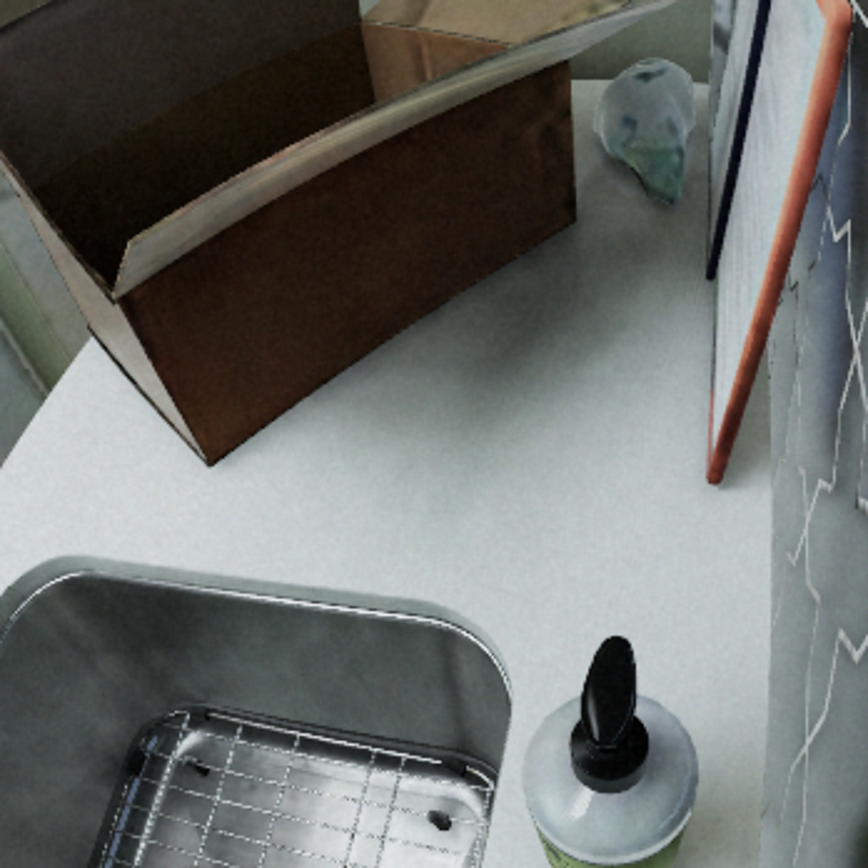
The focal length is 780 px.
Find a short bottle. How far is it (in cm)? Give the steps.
Position in the image: (589, 824)
Edges: (526, 798), (695, 798)
Size in pixels = 695 - 526 = 169 px
Real size ~ 6.1 cm
Depth = focal length * real size / size in pixels = 780 * 6.1 / 169 = 28.2 cm
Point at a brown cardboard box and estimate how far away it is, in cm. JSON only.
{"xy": [283, 218], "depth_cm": 46.8}
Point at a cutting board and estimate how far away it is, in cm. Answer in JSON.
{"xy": [734, 143], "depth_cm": 51.6}
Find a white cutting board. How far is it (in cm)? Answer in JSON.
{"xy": [774, 210], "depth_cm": 35.4}
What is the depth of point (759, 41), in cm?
44.4
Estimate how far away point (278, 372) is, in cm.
54.5
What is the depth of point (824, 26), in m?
0.26
